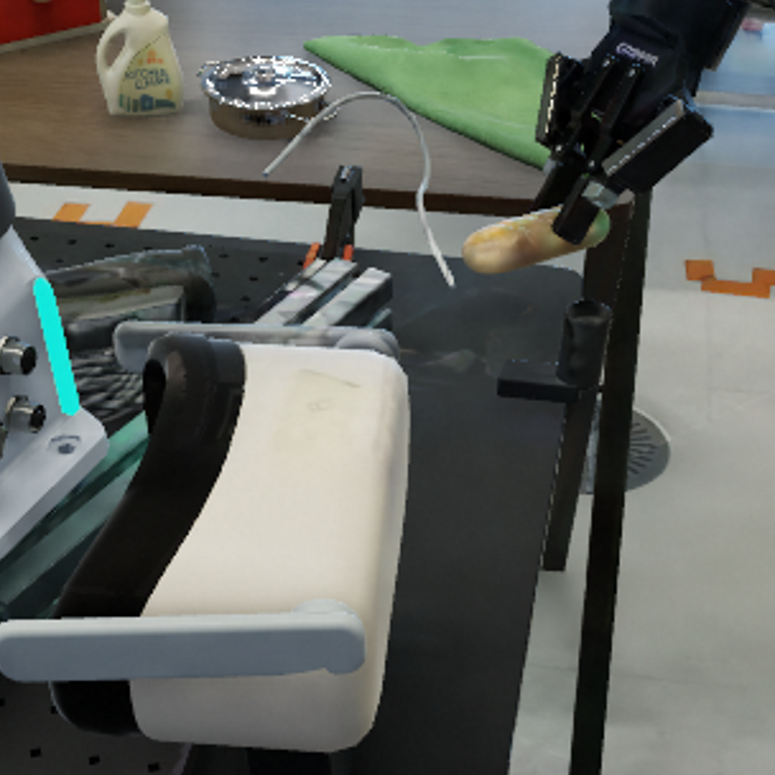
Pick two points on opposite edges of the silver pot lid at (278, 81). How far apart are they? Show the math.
True size ~ 9.7 cm
Opposite edges: (202, 81), (328, 81)
Size in the image = 328 - 202 = 126 px
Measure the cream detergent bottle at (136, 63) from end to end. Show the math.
True size ~ 8.2 cm
Opposite edges: (122, 10), (151, 116)
Size in the image = sqrt((151 - 122)**2 + (116 - 10)**2) = 110 px
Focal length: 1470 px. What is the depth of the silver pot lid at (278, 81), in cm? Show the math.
Depth = focal length * true size / size in the image = 1470 * 9.7 / 126 = 113.2 cm
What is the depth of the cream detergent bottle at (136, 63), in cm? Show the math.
Depth = focal length * true size / size in the image = 1470 * 8.2 / 110 = 109.6 cm
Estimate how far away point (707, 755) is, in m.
1.579
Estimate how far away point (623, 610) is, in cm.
175.8
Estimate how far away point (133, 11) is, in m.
1.104
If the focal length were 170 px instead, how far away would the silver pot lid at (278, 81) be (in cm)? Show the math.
Depth = focal length * true size / size in the image = 170 * 9.7 / 126 = 13.1 cm
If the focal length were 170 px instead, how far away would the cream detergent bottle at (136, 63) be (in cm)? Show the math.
Depth = focal length * true size / size in the image = 170 * 8.2 / 110 = 12.7 cm
